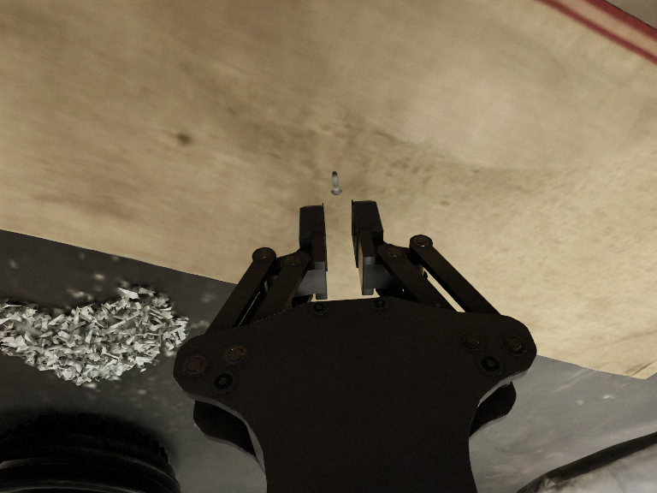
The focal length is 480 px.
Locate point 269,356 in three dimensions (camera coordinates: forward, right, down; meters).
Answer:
(0.120, -0.015, 0.027)

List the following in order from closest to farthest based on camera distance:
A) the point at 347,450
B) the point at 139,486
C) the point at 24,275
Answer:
the point at 347,450 < the point at 24,275 < the point at 139,486

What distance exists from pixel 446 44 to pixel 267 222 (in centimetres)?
9.3

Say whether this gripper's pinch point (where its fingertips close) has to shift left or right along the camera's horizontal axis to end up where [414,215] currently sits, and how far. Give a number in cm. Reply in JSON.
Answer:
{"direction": "right", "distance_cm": 3.2}

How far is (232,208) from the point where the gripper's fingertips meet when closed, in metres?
0.042

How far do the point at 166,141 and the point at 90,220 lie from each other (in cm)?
5.1

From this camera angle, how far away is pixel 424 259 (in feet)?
0.481

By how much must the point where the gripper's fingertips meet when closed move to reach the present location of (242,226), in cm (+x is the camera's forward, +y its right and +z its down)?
(1.6, -3.8, 0.5)

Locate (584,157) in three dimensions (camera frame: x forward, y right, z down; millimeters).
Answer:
(182, 97, -34)

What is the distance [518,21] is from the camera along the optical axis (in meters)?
0.146

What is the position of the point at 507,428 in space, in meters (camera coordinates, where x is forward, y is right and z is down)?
(0.346, 0.129, 0.131)

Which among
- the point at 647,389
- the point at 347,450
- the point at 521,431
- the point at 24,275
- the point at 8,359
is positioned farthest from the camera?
the point at 521,431

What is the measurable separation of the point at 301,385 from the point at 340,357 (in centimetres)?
1.2

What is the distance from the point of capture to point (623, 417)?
34.3 cm

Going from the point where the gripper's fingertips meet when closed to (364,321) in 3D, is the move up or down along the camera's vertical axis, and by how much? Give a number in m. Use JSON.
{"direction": "down", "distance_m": 0.033}

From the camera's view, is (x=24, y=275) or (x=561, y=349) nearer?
(x=24, y=275)

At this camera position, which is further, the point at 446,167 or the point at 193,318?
the point at 193,318

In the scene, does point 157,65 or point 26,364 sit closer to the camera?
point 157,65

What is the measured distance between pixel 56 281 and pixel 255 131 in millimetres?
125

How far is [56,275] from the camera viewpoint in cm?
21.7

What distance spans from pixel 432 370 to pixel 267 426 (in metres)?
0.041

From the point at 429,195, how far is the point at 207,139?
0.087 metres

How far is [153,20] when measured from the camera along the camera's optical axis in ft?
0.463

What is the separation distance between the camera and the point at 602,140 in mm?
177

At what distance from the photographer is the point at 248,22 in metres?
0.142

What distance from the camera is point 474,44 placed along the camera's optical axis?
0.493 ft

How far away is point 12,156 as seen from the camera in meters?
0.169
